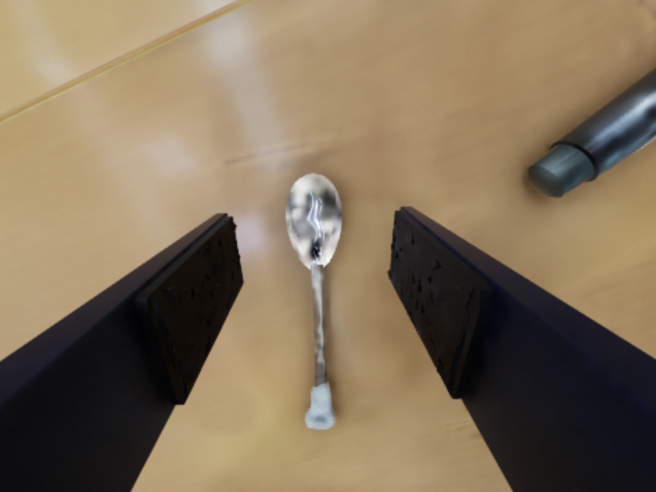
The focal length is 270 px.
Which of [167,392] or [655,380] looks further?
[167,392]

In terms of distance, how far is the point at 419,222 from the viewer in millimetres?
75

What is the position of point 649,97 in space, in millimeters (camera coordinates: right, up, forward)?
(110, 49, 103)

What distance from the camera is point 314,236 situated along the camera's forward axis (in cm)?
12.9

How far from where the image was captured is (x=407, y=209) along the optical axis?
8.7cm

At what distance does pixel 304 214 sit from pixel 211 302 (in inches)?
2.63

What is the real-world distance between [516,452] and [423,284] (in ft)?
0.112

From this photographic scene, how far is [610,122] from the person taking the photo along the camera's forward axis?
105 millimetres

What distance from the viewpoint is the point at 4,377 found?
26 millimetres

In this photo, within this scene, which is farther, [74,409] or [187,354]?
[187,354]

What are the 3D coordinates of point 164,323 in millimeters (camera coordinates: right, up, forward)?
(-29, -14, 45)

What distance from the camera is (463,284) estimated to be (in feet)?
0.156

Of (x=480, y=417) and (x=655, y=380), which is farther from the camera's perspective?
(x=480, y=417)

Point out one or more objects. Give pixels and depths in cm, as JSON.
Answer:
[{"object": "silver long spoon", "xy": [308, 205], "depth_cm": 12.4}, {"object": "black marker pen", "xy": [599, 130], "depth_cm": 10.6}]

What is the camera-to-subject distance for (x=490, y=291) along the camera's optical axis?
44 mm

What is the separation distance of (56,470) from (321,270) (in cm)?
10.5

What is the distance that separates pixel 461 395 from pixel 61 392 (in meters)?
0.061

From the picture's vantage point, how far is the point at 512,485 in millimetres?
39
